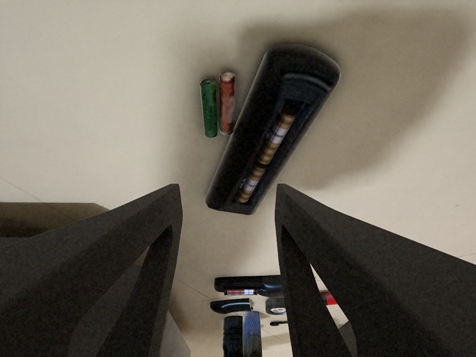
From the jaws, how far left or right is the slim black remote near 280,77? Answer: right 2.8 centimetres
Project the fingertip-to-black battery compartment casing near 274,287 vector onto the approach axis: how long is it? Answer: roughly 19.8 centimetres
Depth estimate for the slim black remote near 280,77, please. Answer: roughly 16.0 centimetres
What's the sideways correction so the jaws line up with the small red battery near 224,91? Answer: left 0.5 centimetres
Looking at the image, is the black battery compartment casing near 274,287 situated on the gripper's left or right? Answer: right
